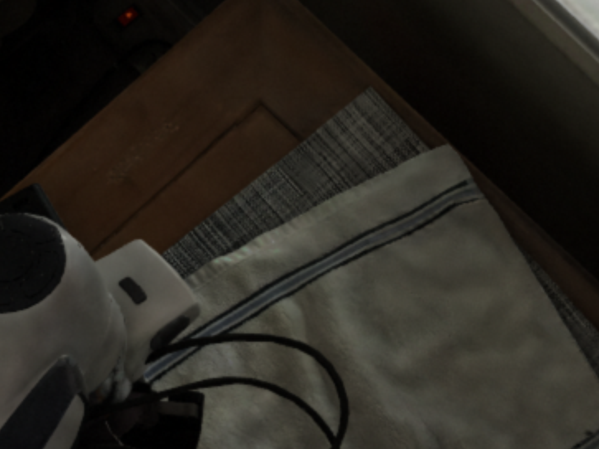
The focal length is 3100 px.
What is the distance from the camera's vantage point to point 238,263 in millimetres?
2384

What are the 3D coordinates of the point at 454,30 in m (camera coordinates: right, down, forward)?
(0.125, -0.156, 2.495)

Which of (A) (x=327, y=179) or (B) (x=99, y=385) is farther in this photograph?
(A) (x=327, y=179)

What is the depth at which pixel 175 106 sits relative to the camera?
8.006 ft

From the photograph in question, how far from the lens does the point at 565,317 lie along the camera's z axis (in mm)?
2369

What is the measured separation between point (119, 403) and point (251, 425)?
0.405 m

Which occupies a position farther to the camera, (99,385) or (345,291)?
(345,291)

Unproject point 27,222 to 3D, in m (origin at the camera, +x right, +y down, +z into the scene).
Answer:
(-0.160, -0.001, 1.833)

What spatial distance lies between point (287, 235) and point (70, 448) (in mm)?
559

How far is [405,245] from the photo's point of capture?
2.389 metres

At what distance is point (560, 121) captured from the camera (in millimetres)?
2445

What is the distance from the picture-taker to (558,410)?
2342 millimetres

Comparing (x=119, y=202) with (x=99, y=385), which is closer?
(x=99, y=385)

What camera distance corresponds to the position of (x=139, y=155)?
2.427 meters

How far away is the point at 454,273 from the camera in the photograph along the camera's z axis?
93.73 inches

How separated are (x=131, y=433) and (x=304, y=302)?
0.358 meters

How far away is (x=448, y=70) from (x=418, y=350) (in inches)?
12.61

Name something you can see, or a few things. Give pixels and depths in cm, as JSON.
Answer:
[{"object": "grey woven placemat", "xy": [322, 172], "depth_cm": 241.8}]
